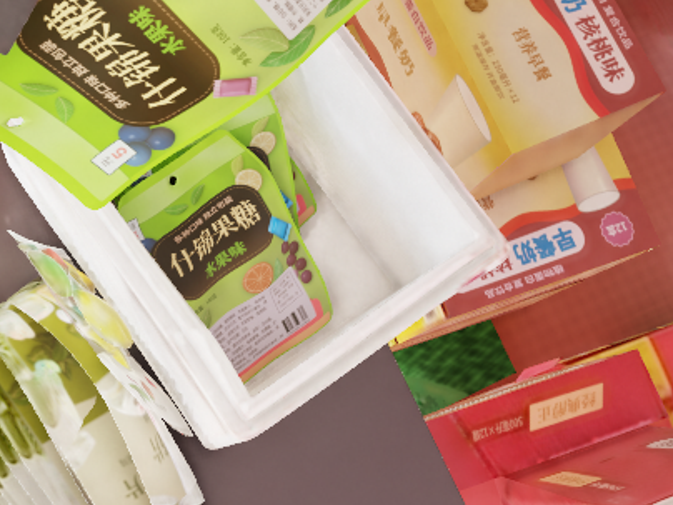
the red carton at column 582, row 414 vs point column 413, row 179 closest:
Point column 413, row 179.
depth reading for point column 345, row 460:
32.7 in.
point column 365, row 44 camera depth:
50.2 in.
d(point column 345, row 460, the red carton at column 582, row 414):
18.3 in.
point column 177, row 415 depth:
30.8 in.
